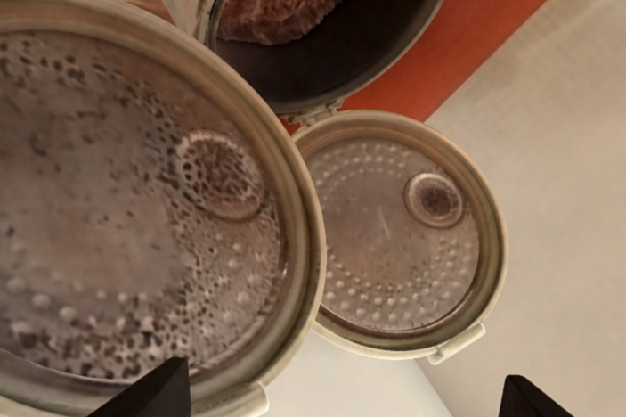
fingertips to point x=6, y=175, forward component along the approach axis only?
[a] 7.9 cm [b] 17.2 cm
b
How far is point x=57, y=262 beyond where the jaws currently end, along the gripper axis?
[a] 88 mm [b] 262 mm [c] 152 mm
c
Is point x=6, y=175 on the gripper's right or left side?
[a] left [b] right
a
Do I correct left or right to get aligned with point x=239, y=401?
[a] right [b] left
b
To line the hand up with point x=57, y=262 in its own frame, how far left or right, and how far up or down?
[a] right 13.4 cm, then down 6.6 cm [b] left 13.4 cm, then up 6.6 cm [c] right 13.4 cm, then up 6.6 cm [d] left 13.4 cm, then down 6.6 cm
d
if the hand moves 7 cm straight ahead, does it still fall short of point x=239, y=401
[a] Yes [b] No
a
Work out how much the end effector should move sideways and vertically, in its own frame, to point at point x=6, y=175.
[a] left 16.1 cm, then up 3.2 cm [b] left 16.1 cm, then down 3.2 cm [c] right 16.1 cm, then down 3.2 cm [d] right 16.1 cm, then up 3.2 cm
b
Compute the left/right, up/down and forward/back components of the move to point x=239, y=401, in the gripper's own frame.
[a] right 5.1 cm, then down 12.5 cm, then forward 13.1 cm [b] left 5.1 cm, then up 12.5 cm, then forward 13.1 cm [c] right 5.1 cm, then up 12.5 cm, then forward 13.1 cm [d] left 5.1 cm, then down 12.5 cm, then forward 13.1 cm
d
